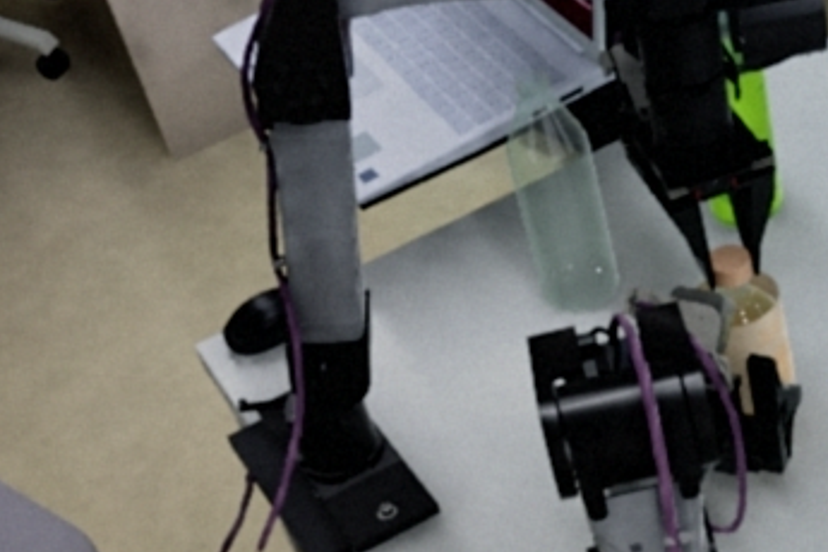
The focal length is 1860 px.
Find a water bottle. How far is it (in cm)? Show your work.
Position in the image: (560, 212)
Edge pixels: (527, 69), (587, 309)
Apparent size = sqrt((587 - 527)^2 + (309 - 69)^2) = 247 px
Real size: about 21.4 cm
Depth = focal length * real size / apparent size = 1860 * 21.4 / 247 = 161.1 cm
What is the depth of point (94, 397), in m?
2.870
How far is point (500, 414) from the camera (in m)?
1.528
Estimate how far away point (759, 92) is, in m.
1.560
